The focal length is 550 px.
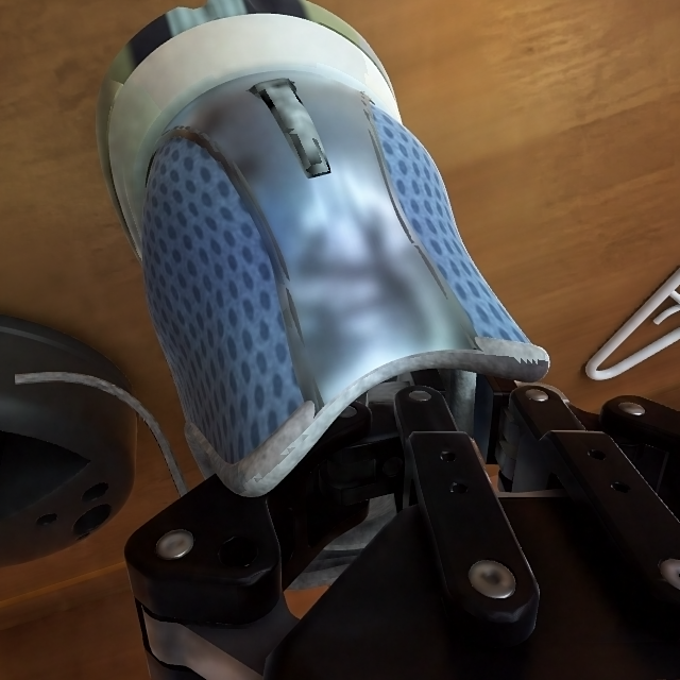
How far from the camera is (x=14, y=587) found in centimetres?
49.5

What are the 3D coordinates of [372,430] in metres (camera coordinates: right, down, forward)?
(0.007, 0.020, 0.123)

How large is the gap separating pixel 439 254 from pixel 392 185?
1.5 cm

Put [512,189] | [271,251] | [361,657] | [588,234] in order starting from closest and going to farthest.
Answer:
1. [361,657]
2. [271,251]
3. [512,189]
4. [588,234]

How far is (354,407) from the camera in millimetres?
121

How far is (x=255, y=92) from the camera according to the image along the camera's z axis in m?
0.104

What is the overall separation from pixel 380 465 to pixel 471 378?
1.31 inches

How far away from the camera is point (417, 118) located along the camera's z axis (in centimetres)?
23.2

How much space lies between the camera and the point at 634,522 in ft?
0.263

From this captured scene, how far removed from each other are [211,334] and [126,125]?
6.1cm

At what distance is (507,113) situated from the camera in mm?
240

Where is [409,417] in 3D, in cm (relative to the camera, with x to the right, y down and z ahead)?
(1.4, 1.6, 11.4)

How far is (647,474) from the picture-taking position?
0.125 m

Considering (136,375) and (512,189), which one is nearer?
(512,189)

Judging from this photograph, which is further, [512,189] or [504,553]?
[512,189]

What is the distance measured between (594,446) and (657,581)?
31 millimetres

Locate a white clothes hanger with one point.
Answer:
(597, 361)

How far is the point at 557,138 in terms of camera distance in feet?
0.837
